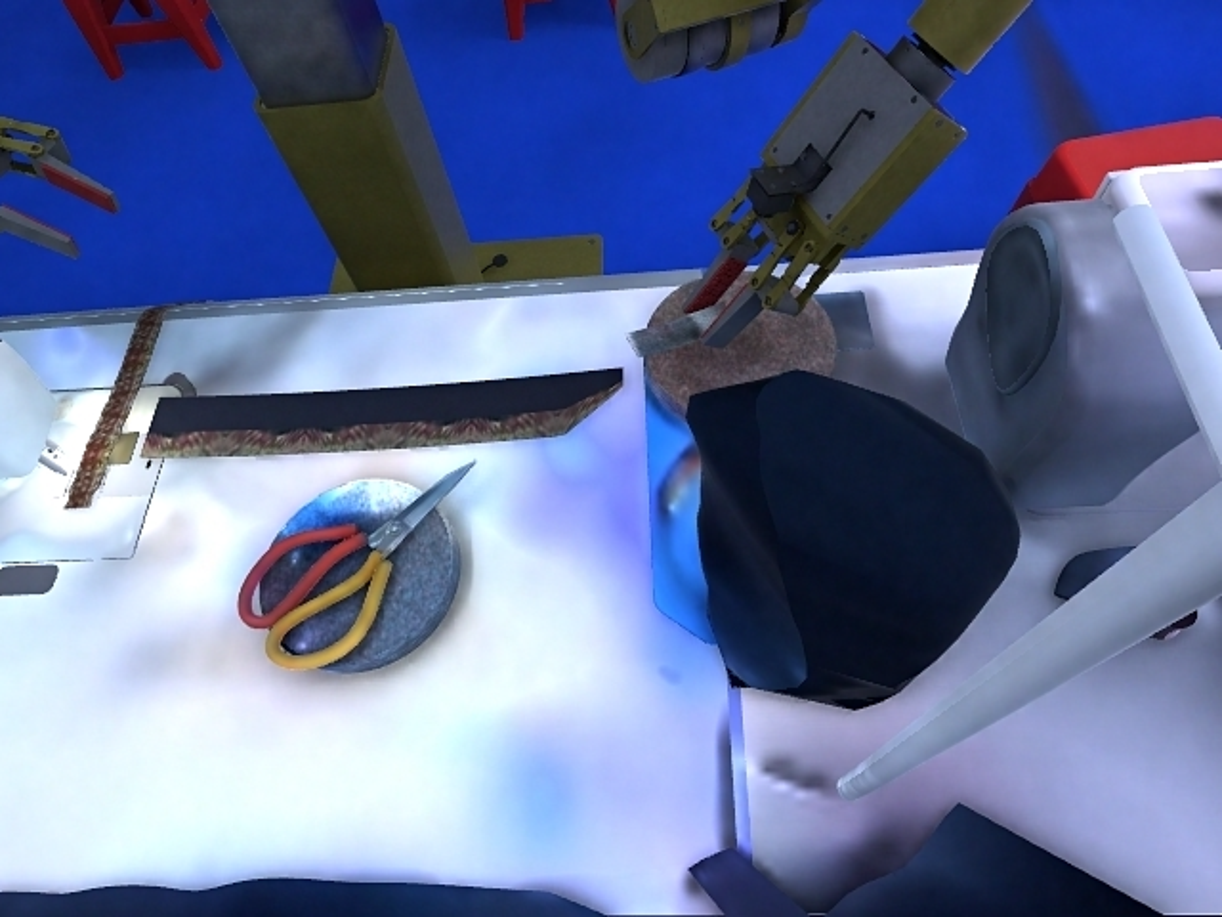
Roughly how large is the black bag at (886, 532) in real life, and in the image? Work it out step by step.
Real span ≈ 19.8 cm
Opposite edges: (700, 554), (1015, 517)
Apparent span = √((1015 - 700)² + (554 - 517)²) = 317 px
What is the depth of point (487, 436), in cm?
65.6
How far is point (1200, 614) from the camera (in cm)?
53.1
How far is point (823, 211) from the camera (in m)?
0.497
